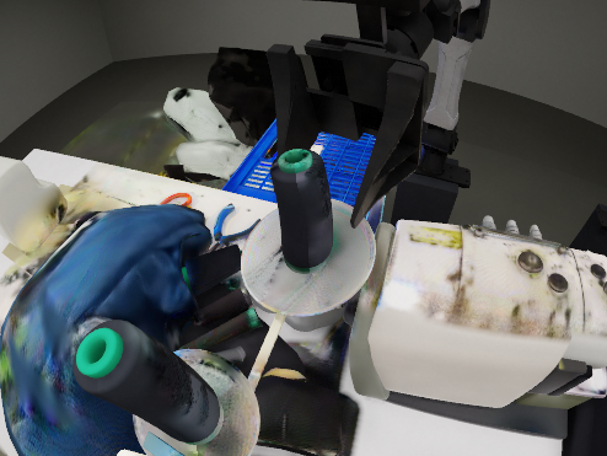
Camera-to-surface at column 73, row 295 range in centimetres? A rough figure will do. 38
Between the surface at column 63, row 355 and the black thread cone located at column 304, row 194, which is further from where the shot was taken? surface at column 63, row 355
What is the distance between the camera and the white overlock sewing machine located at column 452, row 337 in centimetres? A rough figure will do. 26
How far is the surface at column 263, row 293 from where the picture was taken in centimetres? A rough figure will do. 28
